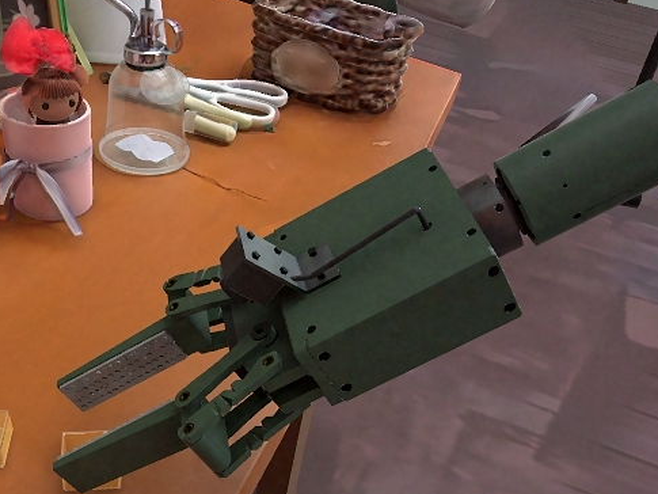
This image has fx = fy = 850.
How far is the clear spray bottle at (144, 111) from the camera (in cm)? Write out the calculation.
Real size ~ 8.4 cm
Opposite edges: (143, 174), (146, 70)
Size in the image = sqrt((146 - 143)**2 + (174 - 70)**2) = 104 px
Distance = focal length * real size / size in the image = 850 * 8.4 / 104 = 68.7 cm
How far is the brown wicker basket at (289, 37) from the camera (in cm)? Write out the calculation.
Real size ~ 16.0 cm
Opposite edges: (253, 14), (401, 79)
Size in the image = sqrt((401 - 253)**2 + (79 - 14)**2) = 162 px
Distance = focal length * real size / size in the image = 850 * 16.0 / 162 = 84.0 cm
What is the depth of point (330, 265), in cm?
38.0
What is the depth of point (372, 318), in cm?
35.6
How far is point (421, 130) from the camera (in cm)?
84.3
